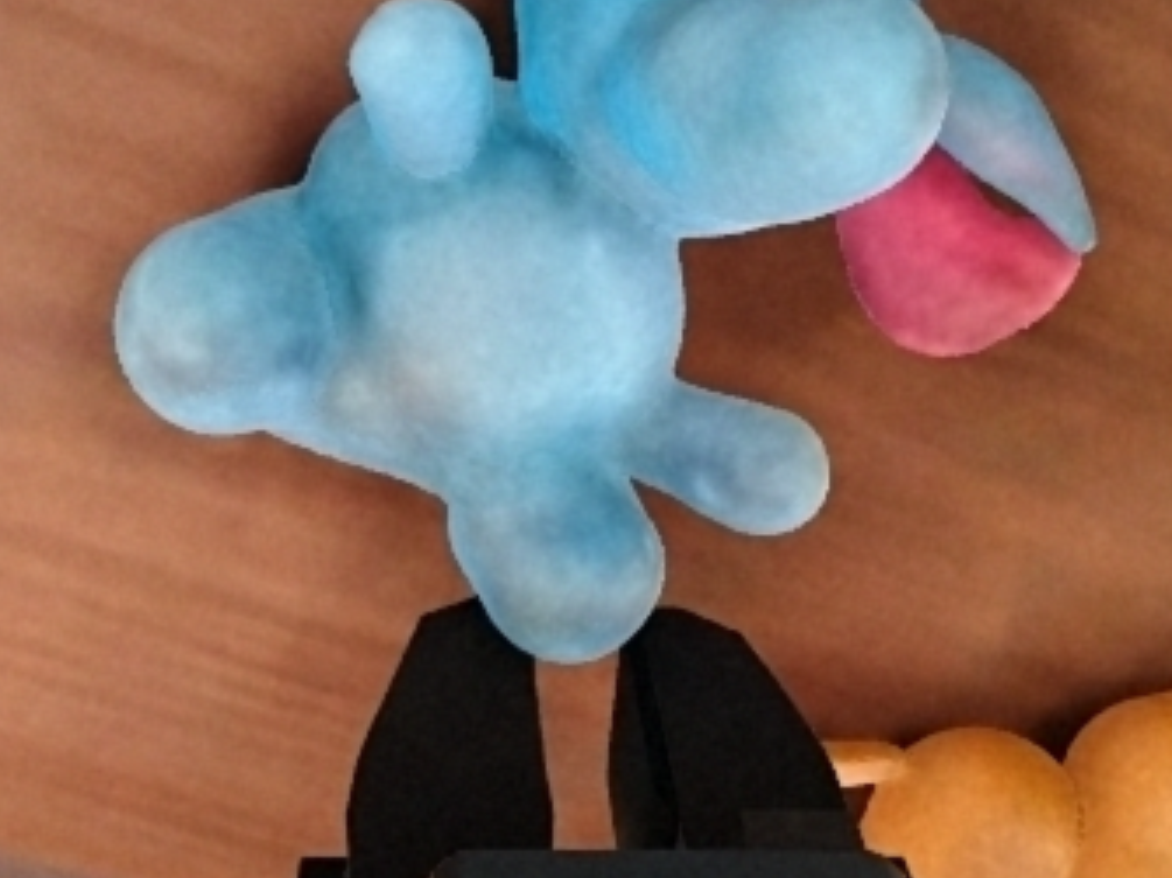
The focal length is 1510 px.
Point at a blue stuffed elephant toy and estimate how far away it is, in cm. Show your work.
Pixel: (491, 323)
Endpoints: (385, 0), (821, 502)
Apparent span = √((821 − 385)² + (502 − 0)²) = 665 px
Real span ≈ 5.5 cm
Distance from the camera = focal length × real span / apparent span = 1510 × 5.5 / 665 = 12.5 cm
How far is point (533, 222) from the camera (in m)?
0.126
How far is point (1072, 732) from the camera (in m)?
0.192
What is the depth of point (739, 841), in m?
0.122
